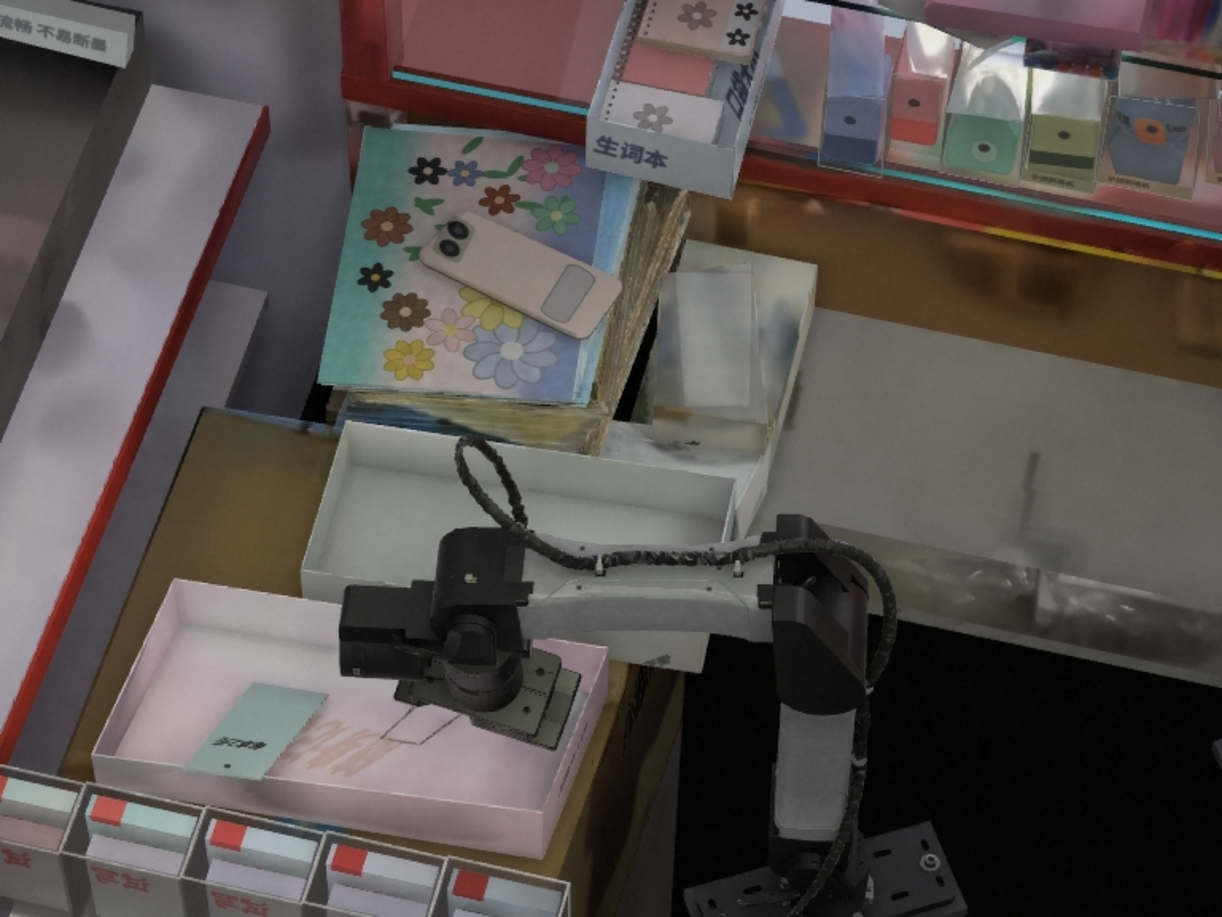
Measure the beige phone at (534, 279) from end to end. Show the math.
True size: about 16.4 cm
Edges: (437, 234), (606, 313)
Size in the image = sqrt((606 - 437)^2 + (313 - 234)^2) = 187 px
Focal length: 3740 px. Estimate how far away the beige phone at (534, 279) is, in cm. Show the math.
Depth = focal length * true size / size in the image = 3740 * 16.4 / 187 = 328.0 cm
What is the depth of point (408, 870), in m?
2.80
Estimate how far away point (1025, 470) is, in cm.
330.8
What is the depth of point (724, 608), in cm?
260.3
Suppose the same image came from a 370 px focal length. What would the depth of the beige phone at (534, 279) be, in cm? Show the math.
Depth = focal length * true size / size in the image = 370 * 16.4 / 187 = 32.4 cm
